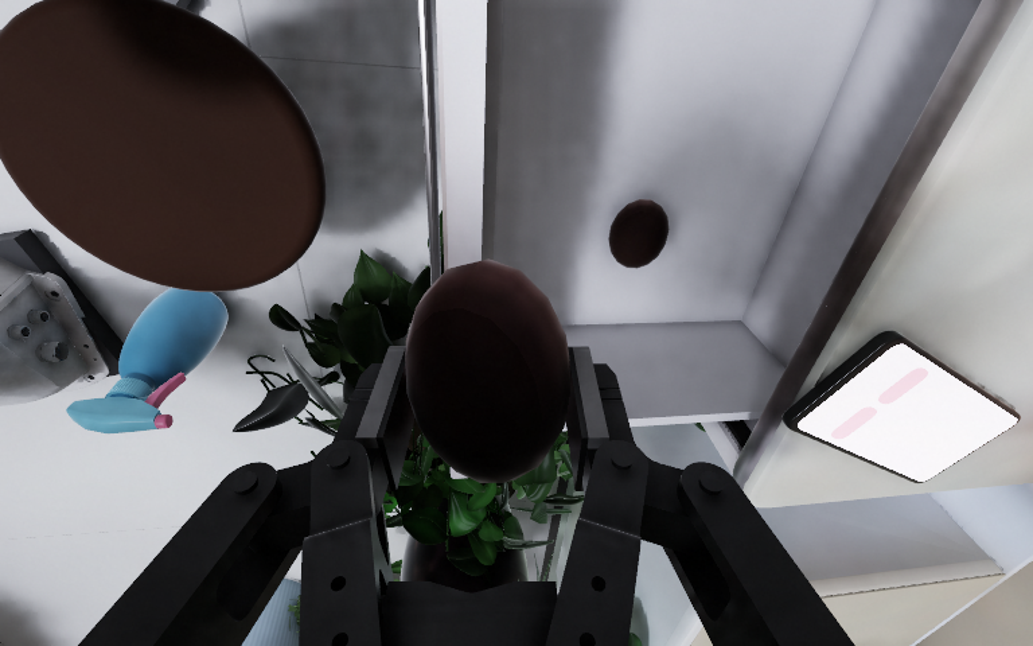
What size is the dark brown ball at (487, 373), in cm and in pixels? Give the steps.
True span ≈ 6.3 cm
Opposite edges: (487, 260), (487, 483)
Apparent span = 483 − 260 = 223 px
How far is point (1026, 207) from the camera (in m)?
0.214
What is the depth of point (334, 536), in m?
0.084
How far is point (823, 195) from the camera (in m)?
0.374
